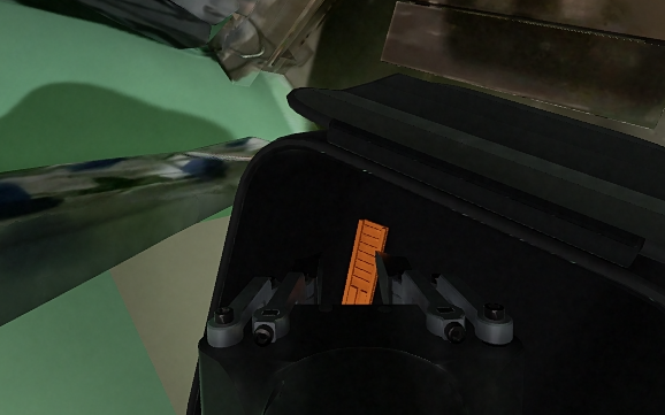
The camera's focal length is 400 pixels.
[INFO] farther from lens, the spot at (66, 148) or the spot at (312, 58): the spot at (312, 58)
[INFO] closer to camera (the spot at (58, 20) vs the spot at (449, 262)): the spot at (449, 262)
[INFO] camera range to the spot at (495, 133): 18.2 centimeters
